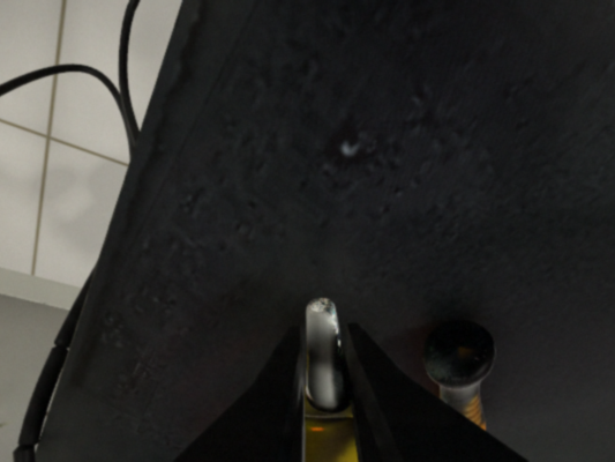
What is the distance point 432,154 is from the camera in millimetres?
99

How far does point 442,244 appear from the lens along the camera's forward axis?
0.376 ft

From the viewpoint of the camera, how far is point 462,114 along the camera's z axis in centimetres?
9.3

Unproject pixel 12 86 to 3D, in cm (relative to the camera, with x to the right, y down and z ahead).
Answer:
(-22.4, -11.0, 34.4)

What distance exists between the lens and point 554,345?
14.0 centimetres

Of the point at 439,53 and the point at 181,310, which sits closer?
the point at 439,53

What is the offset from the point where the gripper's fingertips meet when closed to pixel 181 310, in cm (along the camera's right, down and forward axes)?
(-4.0, -0.7, 1.2)

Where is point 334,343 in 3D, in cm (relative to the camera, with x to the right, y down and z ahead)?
(0.6, 2.6, 10.3)

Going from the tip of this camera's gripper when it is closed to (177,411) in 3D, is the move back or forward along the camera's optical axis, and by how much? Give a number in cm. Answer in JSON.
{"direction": "forward", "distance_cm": 4.3}

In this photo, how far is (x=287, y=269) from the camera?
0.12 m

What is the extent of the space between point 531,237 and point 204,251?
0.277 feet

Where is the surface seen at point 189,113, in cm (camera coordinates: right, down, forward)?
(-2.4, -2.4, 9.3)

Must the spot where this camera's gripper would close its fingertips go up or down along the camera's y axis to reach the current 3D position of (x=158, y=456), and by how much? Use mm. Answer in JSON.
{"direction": "down", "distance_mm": 60}

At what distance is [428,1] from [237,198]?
0.188ft

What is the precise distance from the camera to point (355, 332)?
10.4 centimetres

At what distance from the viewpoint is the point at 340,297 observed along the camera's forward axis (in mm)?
126

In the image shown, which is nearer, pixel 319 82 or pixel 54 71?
pixel 319 82

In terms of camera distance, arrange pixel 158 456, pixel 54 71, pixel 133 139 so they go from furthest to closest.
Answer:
pixel 54 71 > pixel 133 139 > pixel 158 456

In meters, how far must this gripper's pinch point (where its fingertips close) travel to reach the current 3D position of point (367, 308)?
0.02

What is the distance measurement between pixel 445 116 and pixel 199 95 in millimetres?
51

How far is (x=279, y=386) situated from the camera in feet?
0.26

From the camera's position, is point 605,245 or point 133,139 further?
point 133,139

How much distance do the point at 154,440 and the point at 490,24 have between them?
17.5 cm

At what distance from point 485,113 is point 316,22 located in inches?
1.58

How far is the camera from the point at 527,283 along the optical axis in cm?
12.3

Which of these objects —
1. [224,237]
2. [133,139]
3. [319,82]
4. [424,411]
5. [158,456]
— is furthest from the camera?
[133,139]
